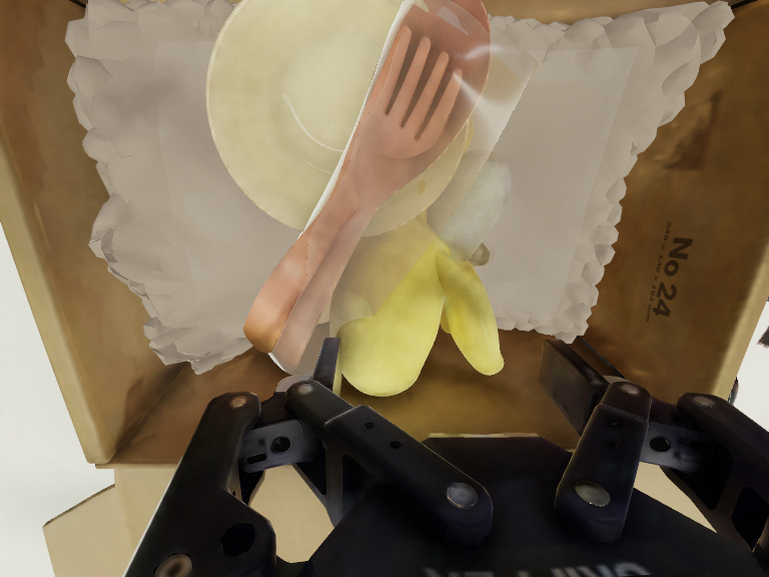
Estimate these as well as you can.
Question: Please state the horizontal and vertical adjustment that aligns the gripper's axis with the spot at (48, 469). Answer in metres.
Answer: 0.248 metres to the left; 0.115 metres down.

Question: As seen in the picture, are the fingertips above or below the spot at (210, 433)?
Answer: Above.

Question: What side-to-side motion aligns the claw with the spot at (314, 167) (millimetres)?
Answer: 53 millimetres to the left.

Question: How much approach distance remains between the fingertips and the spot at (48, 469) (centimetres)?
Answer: 5.1 centimetres.

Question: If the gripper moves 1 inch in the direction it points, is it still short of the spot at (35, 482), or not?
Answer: Yes.

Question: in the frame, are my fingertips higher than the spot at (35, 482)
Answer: Yes.

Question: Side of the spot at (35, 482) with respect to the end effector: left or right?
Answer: Left.

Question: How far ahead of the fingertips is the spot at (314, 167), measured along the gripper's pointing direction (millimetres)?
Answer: 8 millimetres.

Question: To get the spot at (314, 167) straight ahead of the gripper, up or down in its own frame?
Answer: Up.

